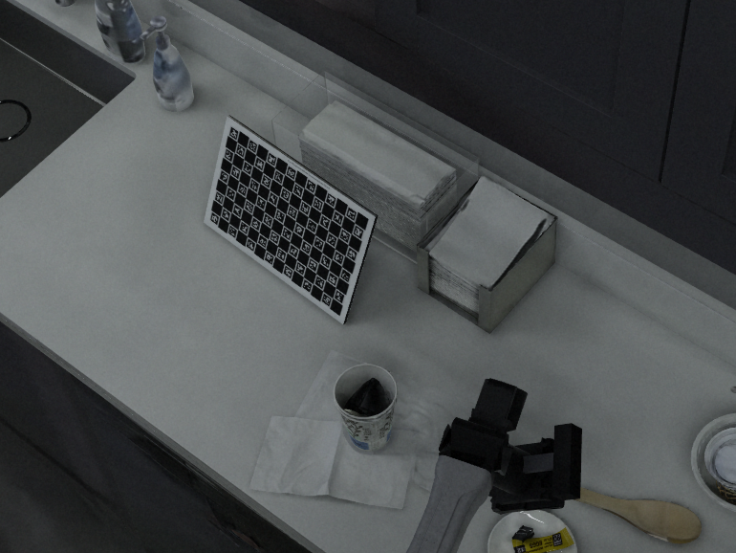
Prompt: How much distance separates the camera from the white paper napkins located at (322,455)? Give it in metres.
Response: 2.17 m.

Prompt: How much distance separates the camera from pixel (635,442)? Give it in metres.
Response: 2.16 m.

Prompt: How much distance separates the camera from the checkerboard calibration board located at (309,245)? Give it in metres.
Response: 2.29 m.

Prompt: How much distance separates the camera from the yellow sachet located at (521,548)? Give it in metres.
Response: 2.06 m.

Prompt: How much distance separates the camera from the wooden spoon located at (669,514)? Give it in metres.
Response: 2.09 m.

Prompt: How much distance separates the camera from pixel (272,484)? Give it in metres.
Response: 2.15 m.

